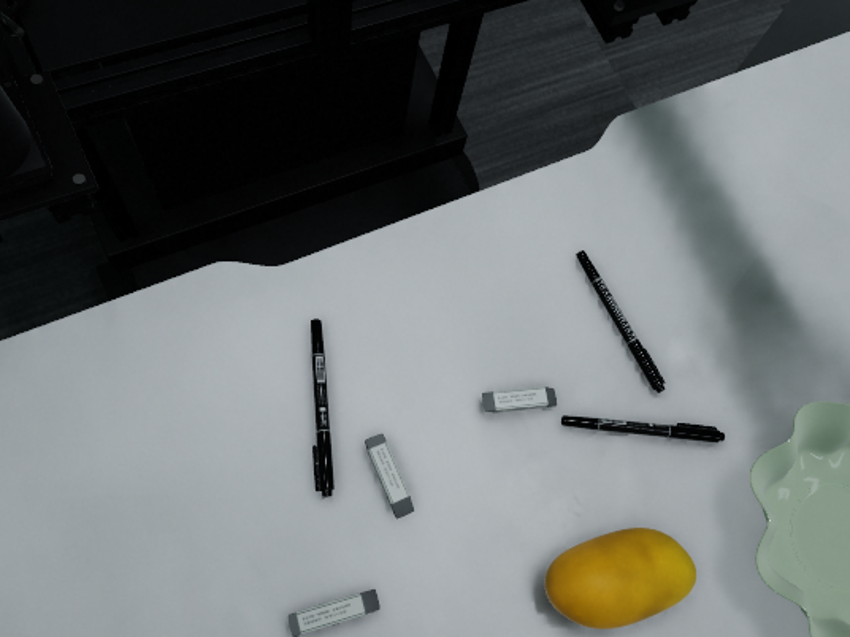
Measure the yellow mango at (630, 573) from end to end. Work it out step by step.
Physical size ≈ 11.4 cm
Edges: (552, 605), (686, 551)
Size in the image = sqrt((686 - 552)^2 + (605 - 551)^2) = 144 px
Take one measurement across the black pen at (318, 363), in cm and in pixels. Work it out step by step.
Physical size ≈ 9.2 cm
Edges: (316, 318), (323, 430)
Size in the image = sqrt((323 - 316)^2 + (430 - 318)^2) = 112 px
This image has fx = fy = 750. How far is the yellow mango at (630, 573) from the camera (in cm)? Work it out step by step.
Depth = focal length * physical size / size in the image = 750 * 11.4 / 144 = 59.4 cm
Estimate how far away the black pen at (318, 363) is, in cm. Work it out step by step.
Depth = focal length * physical size / size in the image = 750 * 9.2 / 112 = 61.6 cm
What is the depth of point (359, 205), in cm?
125.1
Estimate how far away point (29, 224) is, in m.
1.337
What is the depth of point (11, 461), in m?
0.541
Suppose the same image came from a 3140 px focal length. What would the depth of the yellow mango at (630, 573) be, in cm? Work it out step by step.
Depth = focal length * physical size / size in the image = 3140 * 11.4 / 144 = 248.6 cm
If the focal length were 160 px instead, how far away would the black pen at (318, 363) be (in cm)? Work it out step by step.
Depth = focal length * physical size / size in the image = 160 * 9.2 / 112 = 13.1 cm
